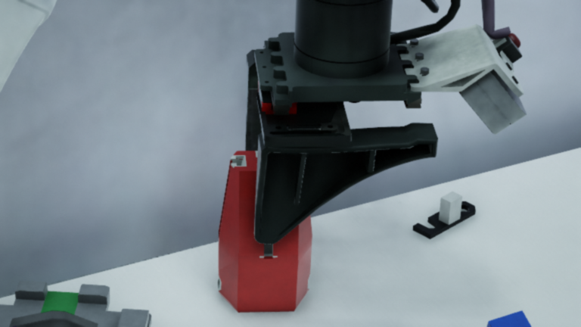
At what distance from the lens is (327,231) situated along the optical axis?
3.594ft

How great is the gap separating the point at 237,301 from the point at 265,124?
13.7cm

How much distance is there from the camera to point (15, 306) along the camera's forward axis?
0.964m

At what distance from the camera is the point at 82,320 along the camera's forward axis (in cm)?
95.8

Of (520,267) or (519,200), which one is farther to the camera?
(519,200)

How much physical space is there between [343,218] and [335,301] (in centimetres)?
10.3

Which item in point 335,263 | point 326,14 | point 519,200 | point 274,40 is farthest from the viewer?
point 519,200

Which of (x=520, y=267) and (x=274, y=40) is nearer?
(x=274, y=40)

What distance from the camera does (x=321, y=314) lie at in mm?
1009

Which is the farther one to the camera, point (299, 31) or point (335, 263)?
point (335, 263)

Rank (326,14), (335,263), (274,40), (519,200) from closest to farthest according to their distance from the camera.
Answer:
1. (326,14)
2. (274,40)
3. (335,263)
4. (519,200)

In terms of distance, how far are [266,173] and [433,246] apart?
0.188 metres

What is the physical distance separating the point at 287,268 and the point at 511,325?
0.152m

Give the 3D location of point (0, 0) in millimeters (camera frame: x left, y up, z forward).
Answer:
(122, 68, 671)

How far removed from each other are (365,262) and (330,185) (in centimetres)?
12.8

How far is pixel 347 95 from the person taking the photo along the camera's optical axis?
0.930m

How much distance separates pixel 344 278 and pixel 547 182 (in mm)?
202

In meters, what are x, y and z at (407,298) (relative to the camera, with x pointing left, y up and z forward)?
(-0.075, -0.087, 1.028)

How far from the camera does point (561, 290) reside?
3.422ft

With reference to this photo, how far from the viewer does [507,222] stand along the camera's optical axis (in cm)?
111.4

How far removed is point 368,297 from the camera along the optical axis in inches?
40.43

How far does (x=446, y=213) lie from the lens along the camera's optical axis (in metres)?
1.098

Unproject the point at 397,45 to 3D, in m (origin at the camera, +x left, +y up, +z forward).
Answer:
(-0.066, 0.073, 0.983)
